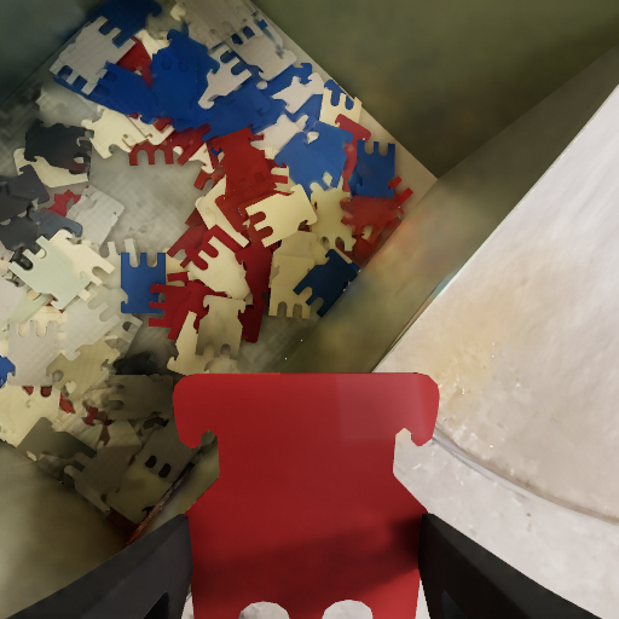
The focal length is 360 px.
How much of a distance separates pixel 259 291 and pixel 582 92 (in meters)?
0.367

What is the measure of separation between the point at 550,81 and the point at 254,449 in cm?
39.0

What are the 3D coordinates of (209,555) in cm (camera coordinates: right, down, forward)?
(-2.3, 5.7, 8.4)

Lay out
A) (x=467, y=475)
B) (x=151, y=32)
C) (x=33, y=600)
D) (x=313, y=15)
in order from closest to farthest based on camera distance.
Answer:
(x=33, y=600), (x=313, y=15), (x=151, y=32), (x=467, y=475)

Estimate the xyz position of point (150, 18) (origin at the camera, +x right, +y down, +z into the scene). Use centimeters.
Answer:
(-20.9, -38.2, 47.9)

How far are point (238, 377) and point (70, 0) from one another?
0.597 meters

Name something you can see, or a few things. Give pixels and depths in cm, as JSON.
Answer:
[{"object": "blue plate", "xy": [138, 301], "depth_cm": 46.8}]

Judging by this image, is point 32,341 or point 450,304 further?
point 450,304

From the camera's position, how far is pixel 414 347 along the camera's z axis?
1.906ft

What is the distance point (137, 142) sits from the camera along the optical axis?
0.472 meters

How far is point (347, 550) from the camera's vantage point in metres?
0.085

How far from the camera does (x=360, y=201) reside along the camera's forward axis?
0.500 meters

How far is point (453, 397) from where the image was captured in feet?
1.913

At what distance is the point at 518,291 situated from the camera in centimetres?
61.8

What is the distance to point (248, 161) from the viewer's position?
1.568 feet

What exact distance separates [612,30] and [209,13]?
45.8cm

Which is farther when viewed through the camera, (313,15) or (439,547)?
(313,15)

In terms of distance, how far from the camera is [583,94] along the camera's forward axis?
0.799 feet
